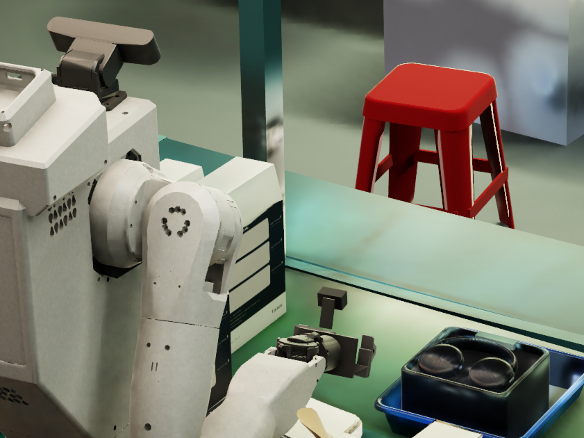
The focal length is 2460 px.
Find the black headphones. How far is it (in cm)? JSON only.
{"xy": [444, 364], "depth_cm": 418.3}
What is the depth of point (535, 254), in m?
4.81
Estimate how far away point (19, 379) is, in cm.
343.5
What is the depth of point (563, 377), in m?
4.35
